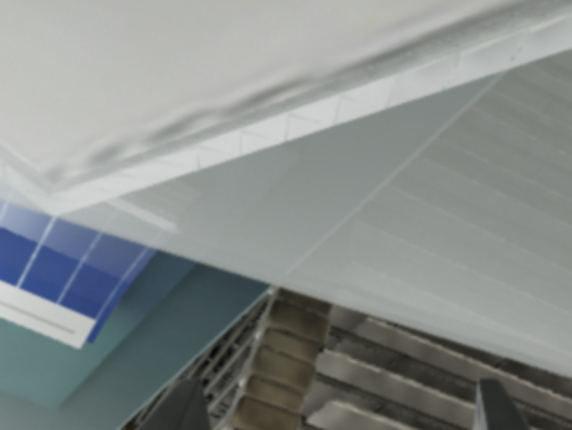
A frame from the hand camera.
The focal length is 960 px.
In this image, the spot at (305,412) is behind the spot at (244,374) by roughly nine centimetres.
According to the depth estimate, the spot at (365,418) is forty-five centimetres from the camera.
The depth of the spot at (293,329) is forty-four centimetres.
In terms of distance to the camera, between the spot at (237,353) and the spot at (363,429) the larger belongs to the spot at (237,353).
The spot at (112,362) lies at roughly sixty-one centimetres from the camera.
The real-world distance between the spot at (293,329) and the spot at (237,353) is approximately thirteen centimetres.
